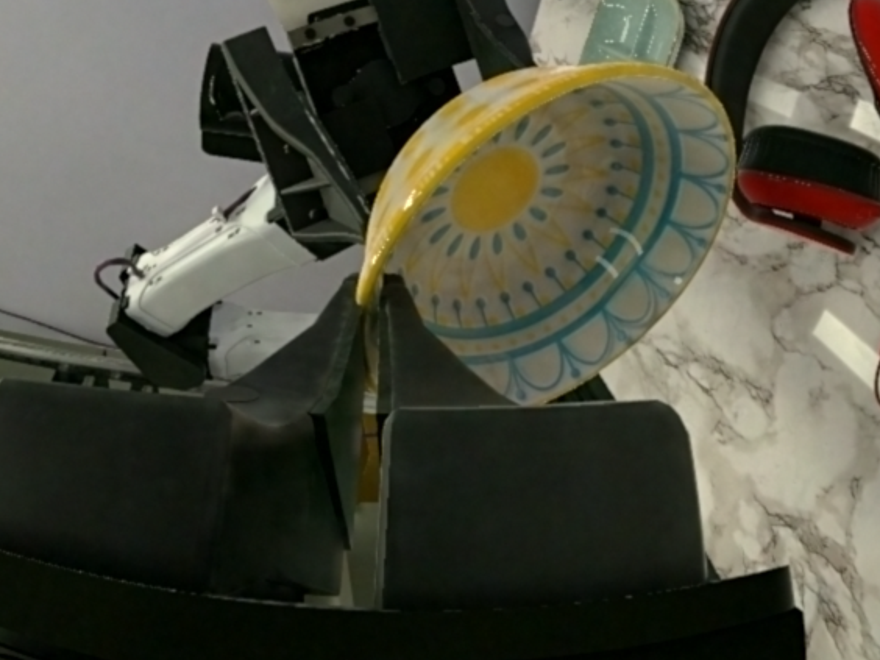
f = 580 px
Question: How far laterally do the gripper fingers have to travel to be aligned with the red headphones seen at (833, 181)?
Answer: Roughly 21.1 cm to the right.

